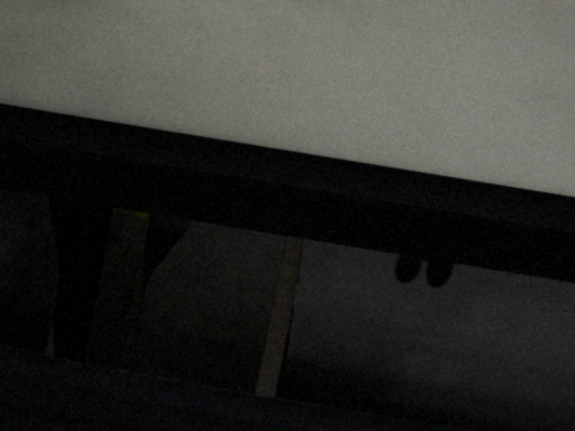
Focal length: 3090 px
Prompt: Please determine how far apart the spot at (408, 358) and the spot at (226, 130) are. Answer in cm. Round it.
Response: Approximately 23 cm.

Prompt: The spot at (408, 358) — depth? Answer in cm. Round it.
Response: 72 cm or so.

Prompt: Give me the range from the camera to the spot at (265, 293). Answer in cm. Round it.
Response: I'd estimate 77 cm.

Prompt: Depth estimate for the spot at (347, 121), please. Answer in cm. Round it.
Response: 49 cm, roughly.

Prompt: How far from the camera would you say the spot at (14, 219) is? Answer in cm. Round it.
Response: I'd say 73 cm.

